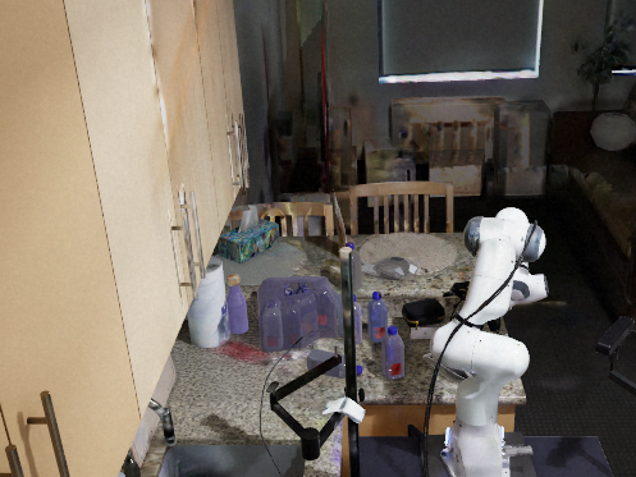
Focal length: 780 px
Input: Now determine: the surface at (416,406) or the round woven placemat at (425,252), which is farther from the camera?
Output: round woven placemat at (425,252)
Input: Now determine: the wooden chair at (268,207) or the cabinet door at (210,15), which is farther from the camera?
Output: wooden chair
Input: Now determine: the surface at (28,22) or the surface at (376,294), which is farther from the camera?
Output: surface at (376,294)
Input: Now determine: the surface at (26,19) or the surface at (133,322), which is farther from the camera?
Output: surface at (133,322)
